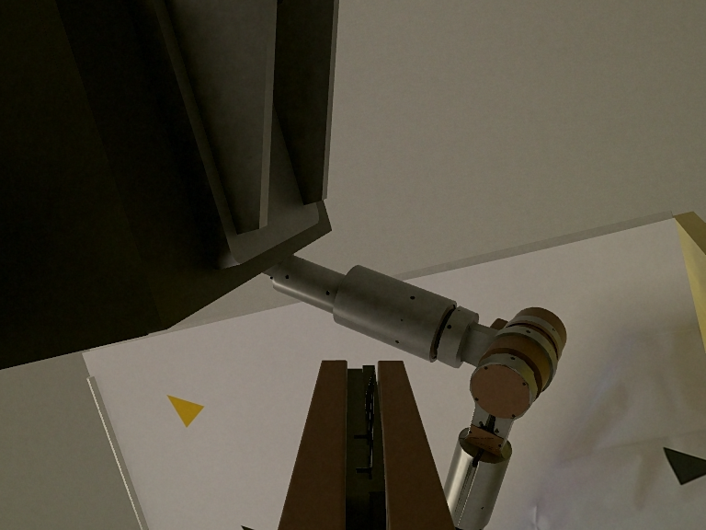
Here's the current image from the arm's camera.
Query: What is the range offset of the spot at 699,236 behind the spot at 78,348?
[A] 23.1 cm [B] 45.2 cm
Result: B
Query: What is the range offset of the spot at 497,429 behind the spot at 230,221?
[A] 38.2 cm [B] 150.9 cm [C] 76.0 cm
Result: A
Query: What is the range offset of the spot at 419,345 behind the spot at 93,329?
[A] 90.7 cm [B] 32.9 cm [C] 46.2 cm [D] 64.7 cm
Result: C
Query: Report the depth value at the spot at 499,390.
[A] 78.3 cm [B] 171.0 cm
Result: A
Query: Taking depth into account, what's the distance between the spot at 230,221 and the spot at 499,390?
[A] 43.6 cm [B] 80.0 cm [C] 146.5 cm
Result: A
